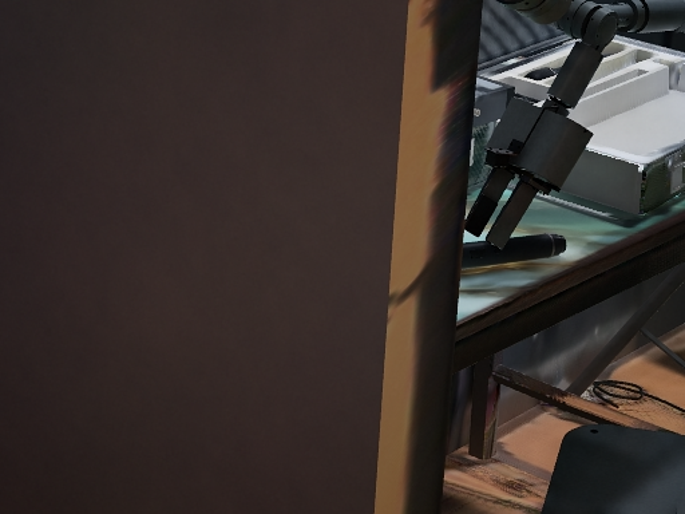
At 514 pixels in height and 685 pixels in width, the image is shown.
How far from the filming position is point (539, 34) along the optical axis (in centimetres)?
342.2

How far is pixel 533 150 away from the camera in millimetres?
2690

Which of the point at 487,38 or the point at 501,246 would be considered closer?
the point at 501,246

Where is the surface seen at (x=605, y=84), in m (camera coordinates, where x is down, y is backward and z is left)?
(-0.271, -3.282, -0.414)

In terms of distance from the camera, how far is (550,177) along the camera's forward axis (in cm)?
266.1

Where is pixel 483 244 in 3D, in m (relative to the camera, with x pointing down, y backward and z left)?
(-0.017, -2.726, -0.185)

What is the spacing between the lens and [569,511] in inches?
118.05

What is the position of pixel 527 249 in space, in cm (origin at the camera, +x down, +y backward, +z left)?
(-1.0, -275.2, -24.5)

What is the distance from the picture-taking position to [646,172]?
2924 mm

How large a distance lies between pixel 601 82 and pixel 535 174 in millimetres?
643

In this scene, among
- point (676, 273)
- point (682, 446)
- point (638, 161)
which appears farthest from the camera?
point (676, 273)

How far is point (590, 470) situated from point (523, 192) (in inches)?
23.50

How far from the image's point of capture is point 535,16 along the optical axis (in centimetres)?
242.8

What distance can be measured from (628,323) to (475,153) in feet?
3.396

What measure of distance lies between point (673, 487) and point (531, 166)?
65.7 centimetres

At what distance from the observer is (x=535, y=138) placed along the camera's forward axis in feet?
8.847

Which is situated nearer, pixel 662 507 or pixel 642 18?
pixel 642 18

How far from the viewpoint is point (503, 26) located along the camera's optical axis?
3.346 m

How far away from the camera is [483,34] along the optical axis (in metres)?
3.307

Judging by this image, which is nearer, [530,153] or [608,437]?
[530,153]

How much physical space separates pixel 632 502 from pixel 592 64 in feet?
2.273

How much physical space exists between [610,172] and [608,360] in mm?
1089

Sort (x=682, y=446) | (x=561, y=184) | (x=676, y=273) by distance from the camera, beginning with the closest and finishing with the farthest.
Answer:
(x=561, y=184)
(x=682, y=446)
(x=676, y=273)
